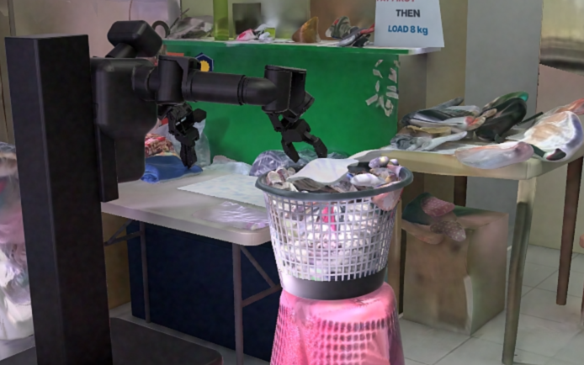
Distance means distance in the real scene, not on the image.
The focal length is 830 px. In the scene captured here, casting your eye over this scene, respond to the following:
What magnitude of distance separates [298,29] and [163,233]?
102.0 centimetres

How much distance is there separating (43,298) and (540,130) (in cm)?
173.0

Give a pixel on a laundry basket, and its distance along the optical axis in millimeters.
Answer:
[308,291], 2308 millimeters

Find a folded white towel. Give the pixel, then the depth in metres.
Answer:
(240,219), 2.640 metres

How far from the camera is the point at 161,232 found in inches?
137.51

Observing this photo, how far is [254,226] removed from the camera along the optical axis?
2527 millimetres

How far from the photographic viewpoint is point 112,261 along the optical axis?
148.86 inches

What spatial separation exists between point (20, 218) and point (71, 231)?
54.9 centimetres

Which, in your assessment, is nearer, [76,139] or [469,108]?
[76,139]

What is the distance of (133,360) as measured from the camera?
8.489 feet

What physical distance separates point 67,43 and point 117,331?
3.465 feet

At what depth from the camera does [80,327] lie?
239.2cm

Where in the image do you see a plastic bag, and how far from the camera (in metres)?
[482, 161], 2.610 metres

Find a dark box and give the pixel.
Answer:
[246,12]

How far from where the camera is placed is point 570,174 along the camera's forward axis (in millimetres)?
3210

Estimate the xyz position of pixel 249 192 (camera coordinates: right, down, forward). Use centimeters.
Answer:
(-15.3, 3.5, 297.9)

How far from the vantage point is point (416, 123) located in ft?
9.944

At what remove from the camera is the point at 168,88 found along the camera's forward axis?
230.1 centimetres

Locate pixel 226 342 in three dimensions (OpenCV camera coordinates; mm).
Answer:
(-268, 658, 3374)

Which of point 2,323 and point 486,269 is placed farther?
point 486,269
